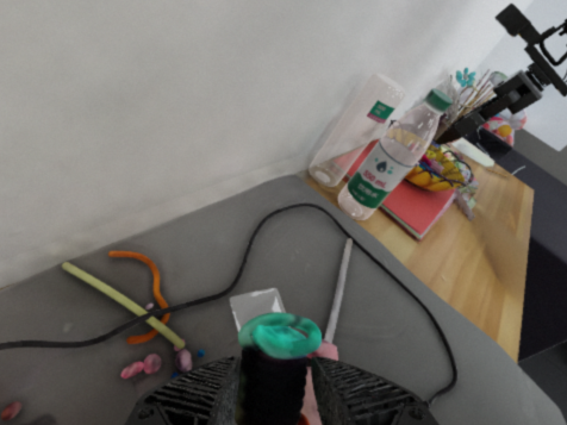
<question>The yellow basket seen at (x=421, y=177) is less than 20 inches from camera, true? (yes/no)</question>
<answer>no</answer>
<question>Of the two, the clear water bottle seen at (x=392, y=149) and the point at (x=355, y=347), which is closest to the camera? Use a full sentence.</question>
<answer>Weighing the clear water bottle seen at (x=392, y=149) against the point at (x=355, y=347) for camera distance, the nearer is the point at (x=355, y=347).</answer>
<question>Does the camera see the point at (x=425, y=270) from a shorter distance than the point at (x=284, y=236)? (yes/no)</question>
<answer>no</answer>
<question>Camera-wise, the point at (x=68, y=275) or the point at (x=411, y=349), which is closer? Use a full sentence.</question>
<answer>Of the point at (x=68, y=275) and the point at (x=411, y=349), the camera is closer to the point at (x=68, y=275).</answer>
<question>How far does the point at (x=104, y=267) sit from the point at (x=355, y=347)? A rough figure will do. Use a full sentence.</question>
<answer>A straight line from the point at (x=355, y=347) to the point at (x=104, y=267) would be 10 inches long.</answer>
<question>Quick check: how far is the clear water bottle seen at (x=392, y=149) from the point at (x=284, y=236)? A rough figure will do. Use a full sentence.</question>
<answer>As the crow flies, the clear water bottle seen at (x=392, y=149) to the point at (x=284, y=236) is 8 inches.</answer>
<question>For this image, determine the depth of the point at (x=167, y=235). A rough figure will do. Use a full sentence.</question>
<answer>By my estimate, the point at (x=167, y=235) is 14 inches from the camera.</answer>
<question>How much distance separates the camera from the point at (x=104, y=267)? A rough figure will do. Use a full sentence.</question>
<answer>In camera coordinates, the point at (x=104, y=267) has a depth of 12 inches.</answer>
